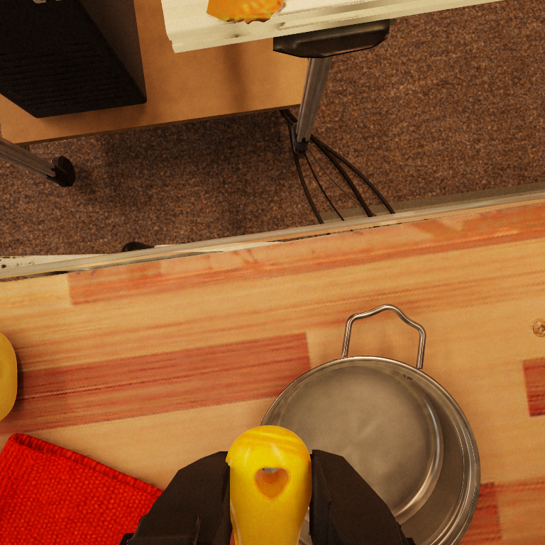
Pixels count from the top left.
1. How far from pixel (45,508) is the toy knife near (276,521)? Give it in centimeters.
roughly 14.4 centimetres
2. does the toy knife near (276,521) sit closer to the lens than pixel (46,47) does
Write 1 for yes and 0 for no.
1
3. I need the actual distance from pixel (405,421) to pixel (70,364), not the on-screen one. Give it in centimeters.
roughly 17.0 centimetres
